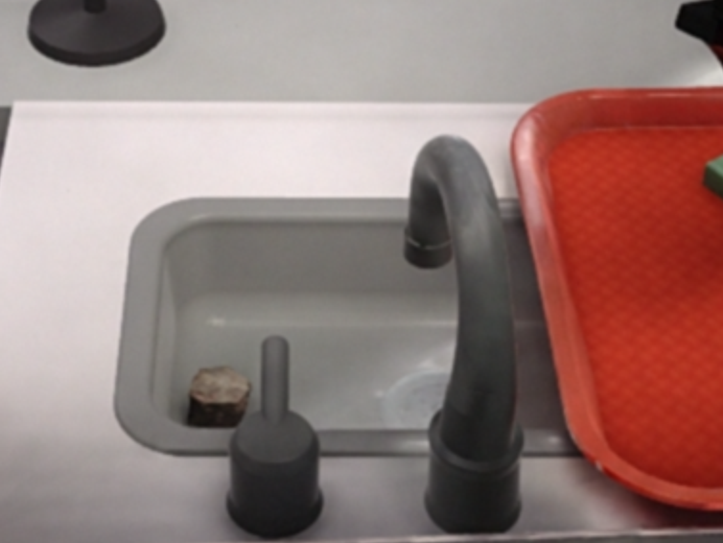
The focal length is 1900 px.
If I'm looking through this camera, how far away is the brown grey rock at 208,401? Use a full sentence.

From the lens, the brown grey rock at 208,401 is about 91.5 cm away.

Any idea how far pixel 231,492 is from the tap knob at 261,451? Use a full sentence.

Between pixel 231,492 and the tap knob at 261,451, the distance is 3.4 cm.

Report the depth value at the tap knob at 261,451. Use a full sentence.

Seen from the camera, the tap knob at 261,451 lies at a depth of 77.9 cm.

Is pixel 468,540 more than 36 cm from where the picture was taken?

Yes.

